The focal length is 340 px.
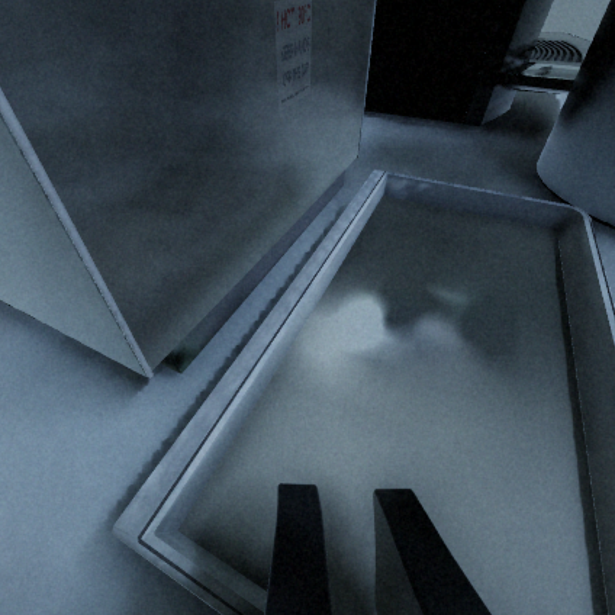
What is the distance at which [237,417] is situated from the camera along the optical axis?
0.284ft

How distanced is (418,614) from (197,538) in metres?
0.05

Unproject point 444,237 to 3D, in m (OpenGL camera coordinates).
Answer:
(0.062, 0.032, -0.153)

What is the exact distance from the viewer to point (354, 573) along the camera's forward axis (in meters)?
0.07

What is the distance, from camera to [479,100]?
0.884 feet

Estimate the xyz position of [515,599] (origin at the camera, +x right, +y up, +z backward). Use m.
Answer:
(0.040, -0.056, -0.071)

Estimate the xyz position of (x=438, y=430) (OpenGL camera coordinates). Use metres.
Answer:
(0.034, -0.032, -0.093)

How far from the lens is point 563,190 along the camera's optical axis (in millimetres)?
196

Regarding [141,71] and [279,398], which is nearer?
[141,71]

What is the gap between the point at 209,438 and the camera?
78 mm

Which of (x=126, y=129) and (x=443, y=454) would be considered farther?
(x=443, y=454)

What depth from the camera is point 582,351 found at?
10.8 centimetres

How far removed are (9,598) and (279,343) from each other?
0.266 feet

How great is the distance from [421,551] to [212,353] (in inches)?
3.62

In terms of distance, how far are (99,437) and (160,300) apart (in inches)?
1.91

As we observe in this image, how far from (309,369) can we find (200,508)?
0.04m

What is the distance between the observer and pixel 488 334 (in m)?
0.12

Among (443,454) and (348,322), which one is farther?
(348,322)

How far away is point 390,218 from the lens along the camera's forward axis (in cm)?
16.3

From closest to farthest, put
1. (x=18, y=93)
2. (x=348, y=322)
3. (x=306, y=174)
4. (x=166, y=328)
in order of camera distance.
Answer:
(x=18, y=93), (x=166, y=328), (x=348, y=322), (x=306, y=174)

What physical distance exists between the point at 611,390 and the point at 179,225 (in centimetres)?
12.0

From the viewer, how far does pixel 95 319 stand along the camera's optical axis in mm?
82

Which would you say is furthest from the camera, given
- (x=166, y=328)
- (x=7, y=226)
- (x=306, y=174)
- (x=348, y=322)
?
(x=306, y=174)
